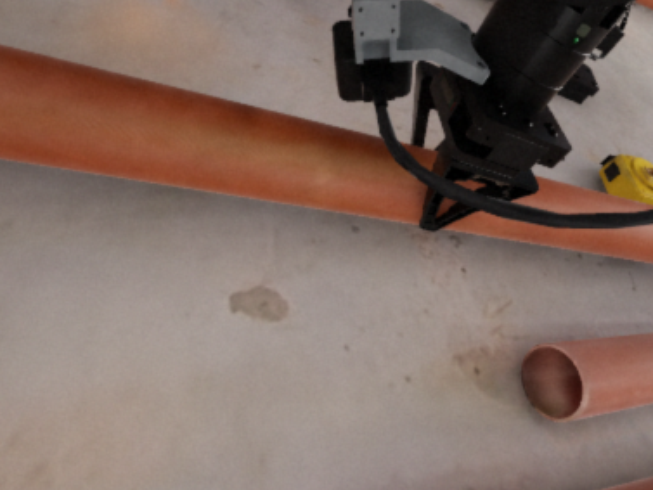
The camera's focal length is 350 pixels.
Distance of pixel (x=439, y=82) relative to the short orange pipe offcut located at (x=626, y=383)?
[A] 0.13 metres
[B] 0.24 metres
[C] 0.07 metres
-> B
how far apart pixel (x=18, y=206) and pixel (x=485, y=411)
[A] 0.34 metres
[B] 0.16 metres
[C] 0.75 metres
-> A
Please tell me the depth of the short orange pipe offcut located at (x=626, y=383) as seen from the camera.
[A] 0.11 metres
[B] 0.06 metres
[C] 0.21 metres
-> C
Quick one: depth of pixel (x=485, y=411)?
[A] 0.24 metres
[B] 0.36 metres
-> A
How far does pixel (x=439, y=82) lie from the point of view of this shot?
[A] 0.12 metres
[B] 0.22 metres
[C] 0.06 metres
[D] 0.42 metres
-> B
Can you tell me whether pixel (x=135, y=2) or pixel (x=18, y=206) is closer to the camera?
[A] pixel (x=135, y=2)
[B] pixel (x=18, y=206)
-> B
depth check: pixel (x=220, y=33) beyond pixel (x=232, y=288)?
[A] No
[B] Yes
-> B
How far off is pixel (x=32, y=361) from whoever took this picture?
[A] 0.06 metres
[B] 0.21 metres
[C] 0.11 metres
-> B
